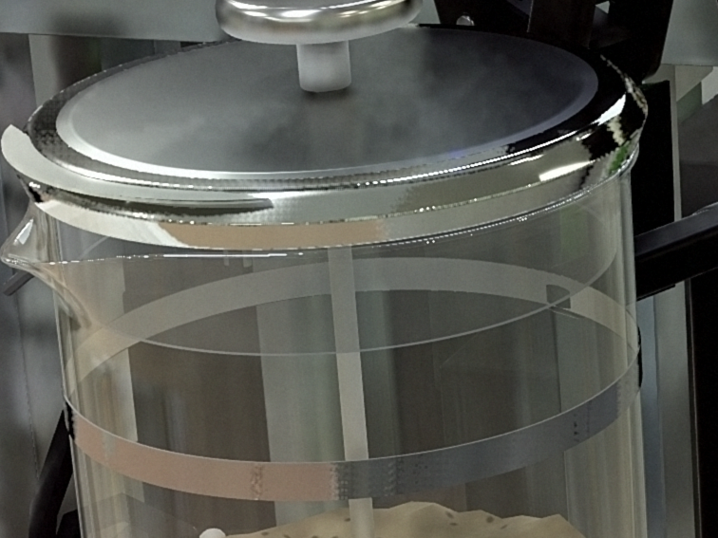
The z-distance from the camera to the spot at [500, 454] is 0.46 m.
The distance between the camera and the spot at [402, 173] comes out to 0.44 m.
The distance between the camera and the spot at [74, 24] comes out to 2.10 m.
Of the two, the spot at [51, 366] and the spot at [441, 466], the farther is the spot at [51, 366].
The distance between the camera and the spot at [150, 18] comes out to 2.07 m.
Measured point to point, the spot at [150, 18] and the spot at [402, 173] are 1.64 m apart.
